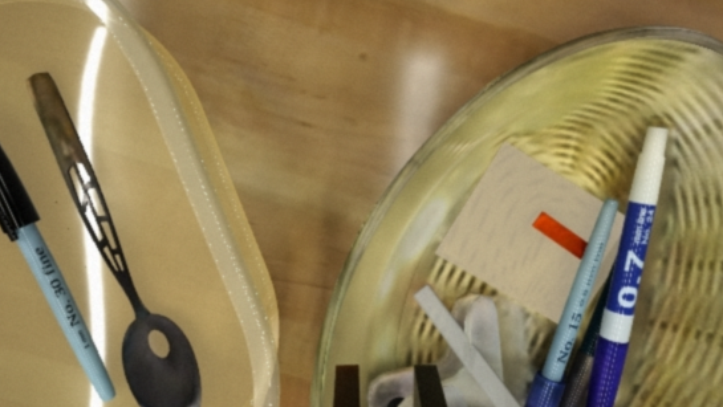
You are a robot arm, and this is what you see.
Comparing the point at x=682, y=137 and the dark metal utensil near x=175, y=383, the smaller distance from the camera belongs to the point at x=682, y=137.
The point at x=544, y=381 sits 249 mm from the camera.
The z-distance from the camera to the light blue pen near x=535, y=405 is 251 mm.
Measured from the camera, the strip near x=499, y=389 is 235 mm away.
